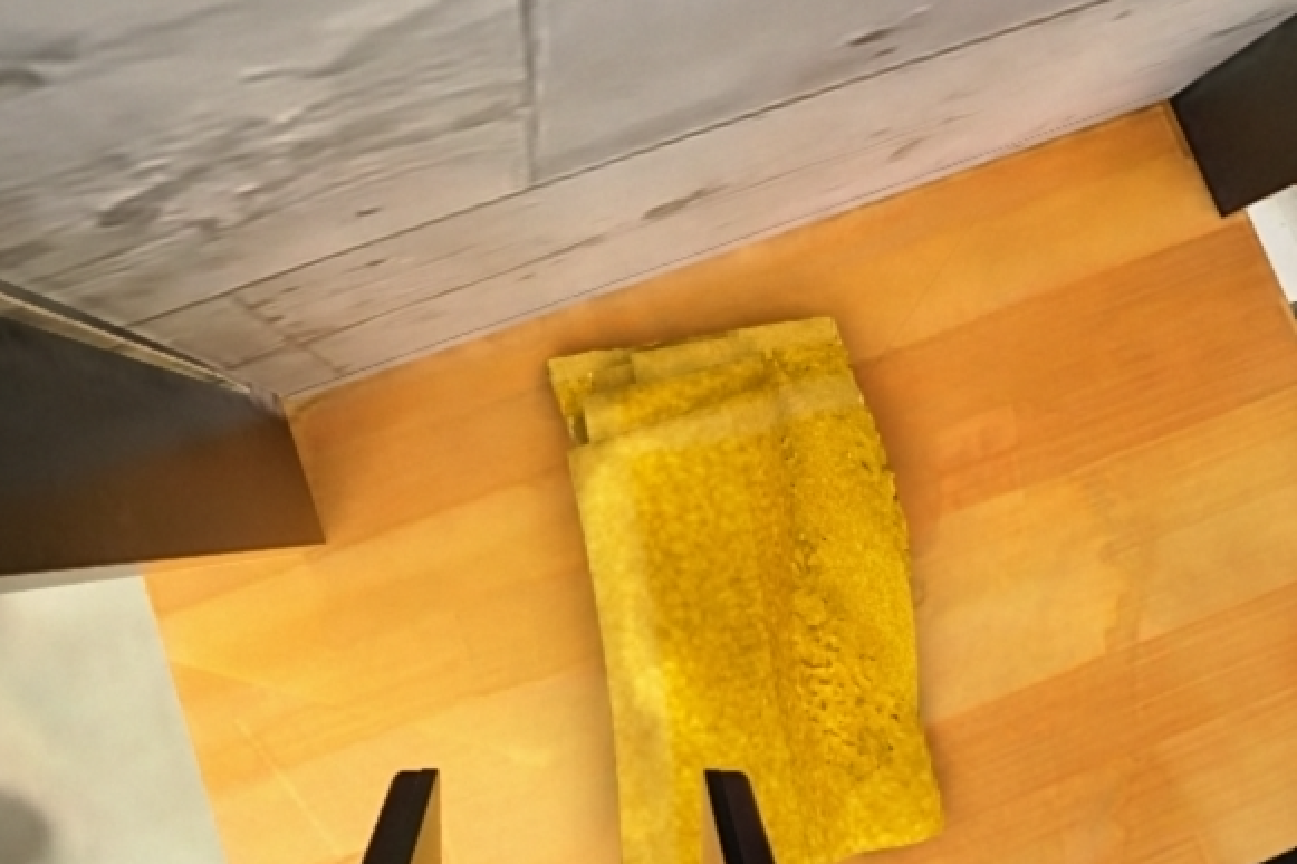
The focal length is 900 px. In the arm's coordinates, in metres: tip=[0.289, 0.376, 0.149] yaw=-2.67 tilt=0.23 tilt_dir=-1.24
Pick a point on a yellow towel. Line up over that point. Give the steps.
Yellow towel: at (800, 677)
Going straight down, the gripper lands at: (561, 651)
Error right in the image ≈ 0.075 m
Error up in the image ≈ -0.006 m
Image right, in the arm's axes = (cos(yaw), sin(yaw)) = (cos(-2.67), sin(-2.67)) = (-0.891, -0.454)
Image up, in the arm's axes = (-sin(yaw), cos(yaw)) = (0.454, -0.891)
Move = error right · image right + error up · image up = 0.075 · (-0.891, -0.454) + (-0.006) · (0.454, -0.891) = (-0.070, -0.029) m
Goal = tip + move = (0.289, 0.376) + (-0.070, -0.029) = (0.219, 0.347) m
Distance to move = √((-0.070)² + (-0.029)²) = 0.076 m
Lined up before the move (within 0.02 m)? 0.076 ≥ 0.02, so no
